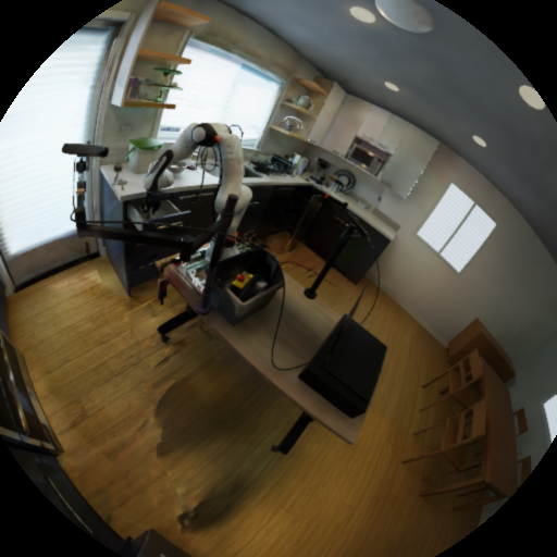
Prompt: Looking at this photo, what's the depth of the spot at pixel (139,131), in centimeters? Tell me briefly.
Response: Close to 121.5 cm.

Prompt: Distance, the spot at pixel (151,188) to the spot at pixel (132,175), in centimeters? Tell me briefly.
Response: Around 55.2 cm, point to point.

Prompt: Distance of the spot at pixel (45,276) from the lens, in centimeters? Tell me briefly.
Response: I'd estimate 118.0 cm.

Prompt: Estimate the distance between the camera and the spot at pixel (151,188). Give it in centimeters. Tell me briefly.
Response: The depth is 90.3 cm.

Prompt: Identify whichever of the spot at pixel (126,429) and the spot at pixel (209,384) lies farther from the camera. Tell me briefly.
Response: The spot at pixel (209,384) is farther.

Prompt: For the log: distance between the spot at pixel (126,429) and the spot at pixel (209,376), in centimeters? Tell me briefly.
Response: approx 70.2 cm

Prompt: What's the depth of the spot at pixel (132,175) in this frame, in centimeters? Tell me briefly.
Response: The depth is 118.1 cm.

